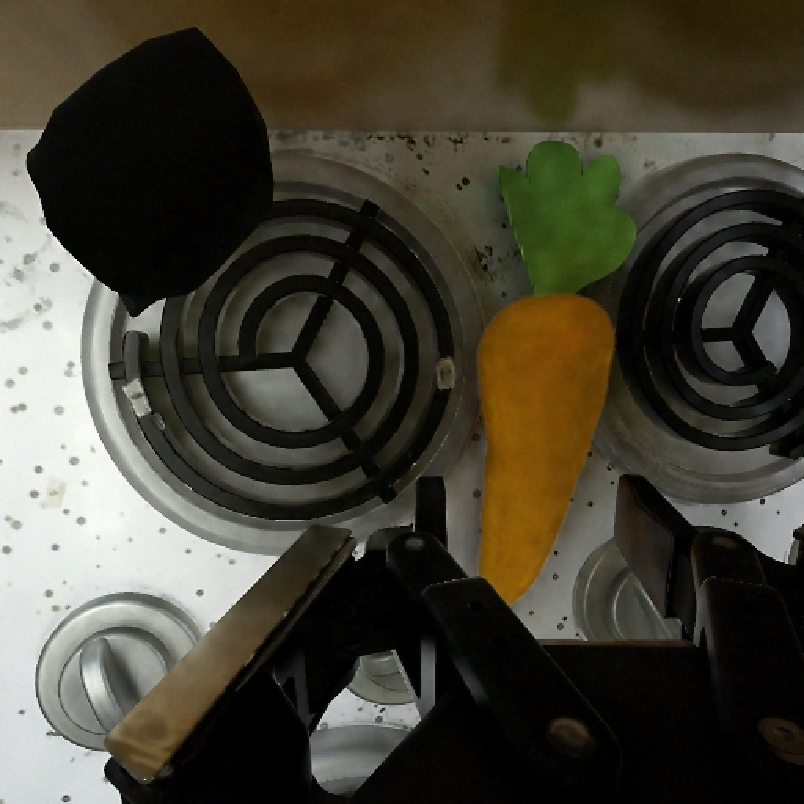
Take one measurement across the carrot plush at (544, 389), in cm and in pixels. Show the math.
Physical span ≈ 16.3 cm
Endpoints: (521, 599), (572, 146)
Span in the image = √((572 - 521)² + (599 - 146)²) = 456 px
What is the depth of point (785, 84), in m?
0.18
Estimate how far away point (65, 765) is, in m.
0.20
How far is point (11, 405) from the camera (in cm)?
18.6
